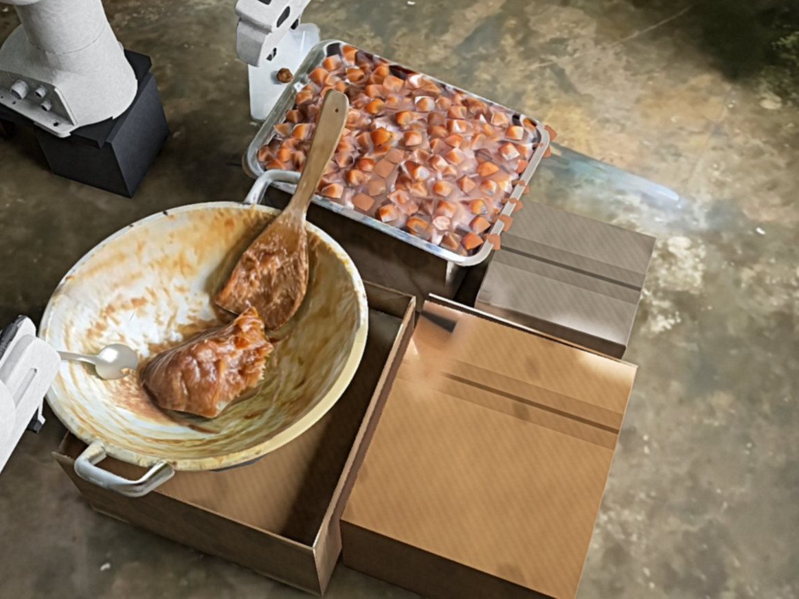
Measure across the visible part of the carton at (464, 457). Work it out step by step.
Real size ≈ 27.2 cm
Edge pixels: (375, 427), (600, 505)
Size in pixels = √((600 − 375)² + (505 − 427)²) = 238 px
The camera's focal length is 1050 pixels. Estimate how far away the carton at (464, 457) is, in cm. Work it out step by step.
Depth = focal length × real size / size in pixels = 1050 × 27.2 / 238 = 120.0 cm
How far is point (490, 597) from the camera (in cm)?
123.7
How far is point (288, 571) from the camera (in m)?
1.299
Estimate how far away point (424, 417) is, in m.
1.255
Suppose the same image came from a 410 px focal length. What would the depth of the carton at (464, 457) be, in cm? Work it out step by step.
Depth = focal length × real size / size in pixels = 410 × 27.2 / 238 = 46.9 cm
